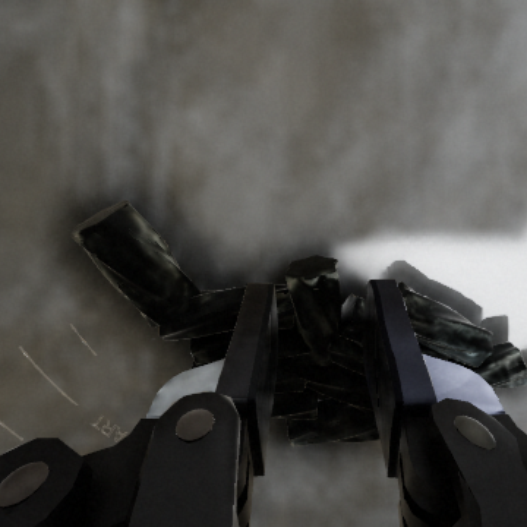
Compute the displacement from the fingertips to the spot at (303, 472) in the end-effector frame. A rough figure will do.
0 cm to the left, 9 cm down and 1 cm forward to get there.
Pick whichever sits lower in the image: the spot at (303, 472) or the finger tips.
In the image, the spot at (303, 472) appears lower than the finger tips.
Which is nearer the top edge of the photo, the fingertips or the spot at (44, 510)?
The fingertips are closer to the top edge than the spot at (44, 510).
